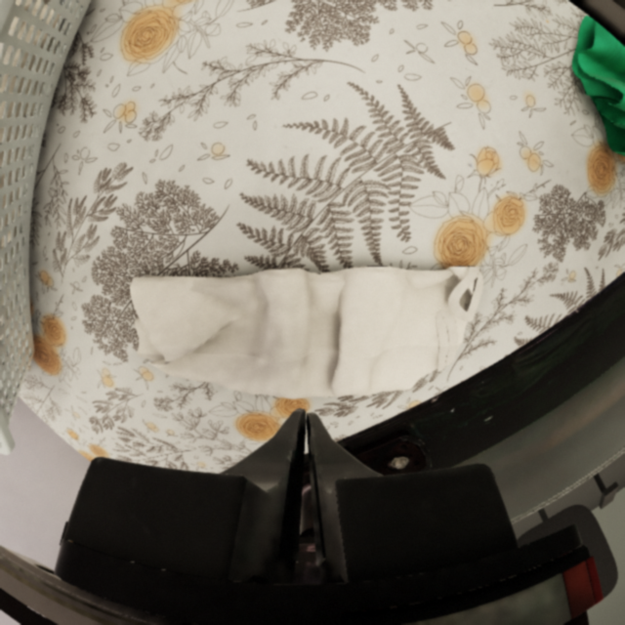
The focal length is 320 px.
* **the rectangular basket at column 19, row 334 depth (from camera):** 173mm
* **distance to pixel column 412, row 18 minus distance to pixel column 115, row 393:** -125mm
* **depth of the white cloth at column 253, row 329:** 187mm
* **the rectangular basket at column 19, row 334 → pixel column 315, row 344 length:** 235mm
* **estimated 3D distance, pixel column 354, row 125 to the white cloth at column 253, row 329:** 132mm
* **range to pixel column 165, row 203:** 169mm
